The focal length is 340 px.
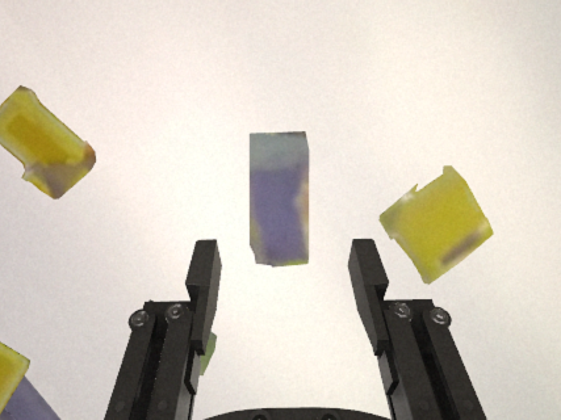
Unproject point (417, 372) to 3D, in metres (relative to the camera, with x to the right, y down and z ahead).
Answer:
(0.034, 0.041, 0.087)

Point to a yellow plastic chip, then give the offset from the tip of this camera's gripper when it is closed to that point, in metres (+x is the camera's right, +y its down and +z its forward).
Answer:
(431, 242), offset (0.062, -0.004, 0.023)

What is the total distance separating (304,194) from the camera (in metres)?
0.141

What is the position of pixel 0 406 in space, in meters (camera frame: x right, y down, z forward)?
(-0.126, 0.089, 0.148)

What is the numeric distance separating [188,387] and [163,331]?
0.056 ft

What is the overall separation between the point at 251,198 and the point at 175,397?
0.079 metres

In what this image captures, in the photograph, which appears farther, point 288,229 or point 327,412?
point 288,229

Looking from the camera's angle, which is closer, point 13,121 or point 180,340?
point 180,340

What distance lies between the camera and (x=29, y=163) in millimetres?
135

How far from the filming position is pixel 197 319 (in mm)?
96

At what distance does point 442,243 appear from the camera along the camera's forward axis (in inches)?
5.76

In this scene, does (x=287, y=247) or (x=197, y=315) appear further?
(x=287, y=247)

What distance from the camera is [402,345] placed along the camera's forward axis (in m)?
0.092

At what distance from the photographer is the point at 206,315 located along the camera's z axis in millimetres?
99

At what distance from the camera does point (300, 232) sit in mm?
143

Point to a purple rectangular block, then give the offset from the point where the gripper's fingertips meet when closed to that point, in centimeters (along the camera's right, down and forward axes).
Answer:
(289, 167), offset (0.2, -3.5, 1.6)

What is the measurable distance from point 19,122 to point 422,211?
16.9 centimetres

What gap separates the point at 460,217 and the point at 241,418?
11.8 cm

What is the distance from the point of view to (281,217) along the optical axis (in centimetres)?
14.2
